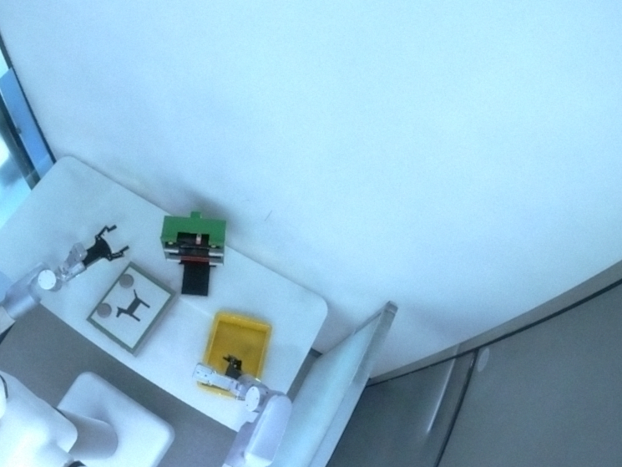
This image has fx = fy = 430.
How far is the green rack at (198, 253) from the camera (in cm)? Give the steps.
True size ≈ 18.7 cm
Endpoints: (163, 251), (224, 255)
Size in pixels = √((224 − 163)² + (255 − 251)²) = 61 px
Distance = focal length × true size ÷ size in pixels = 430 × 18.7 ÷ 61 = 131.8 cm
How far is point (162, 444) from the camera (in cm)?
151.5
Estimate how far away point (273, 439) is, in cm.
82.5
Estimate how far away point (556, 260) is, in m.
0.726
